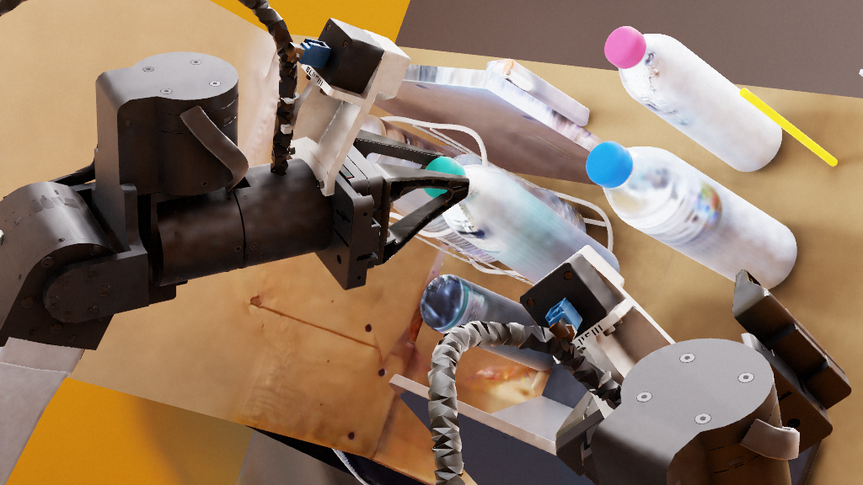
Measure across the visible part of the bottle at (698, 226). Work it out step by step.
True span ≈ 5.4 cm
Edges: (682, 253), (723, 186)
Span in the image = √((723 − 682)² + (253 − 186)²) = 79 px
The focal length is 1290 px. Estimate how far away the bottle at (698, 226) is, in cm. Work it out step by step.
Depth = focal length × true span / span in the image = 1290 × 5.4 / 79 = 88.2 cm
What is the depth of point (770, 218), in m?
0.938
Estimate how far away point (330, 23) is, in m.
0.724
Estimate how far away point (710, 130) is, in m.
0.936
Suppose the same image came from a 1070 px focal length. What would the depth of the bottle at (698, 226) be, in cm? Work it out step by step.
Depth = focal length × true span / span in the image = 1070 × 5.4 / 79 = 73.1 cm
